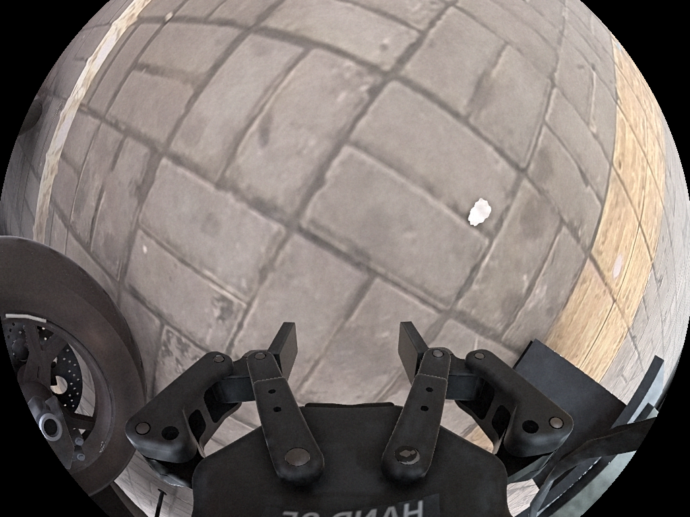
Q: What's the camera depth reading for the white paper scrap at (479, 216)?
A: 0.24 meters
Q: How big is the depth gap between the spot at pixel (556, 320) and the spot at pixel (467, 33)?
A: 0.07 meters
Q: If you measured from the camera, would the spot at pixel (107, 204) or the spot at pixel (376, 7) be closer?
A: The spot at pixel (376, 7)
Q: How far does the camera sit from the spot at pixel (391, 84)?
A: 0.21 meters
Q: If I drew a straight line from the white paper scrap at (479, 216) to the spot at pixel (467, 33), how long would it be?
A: 0.27 meters
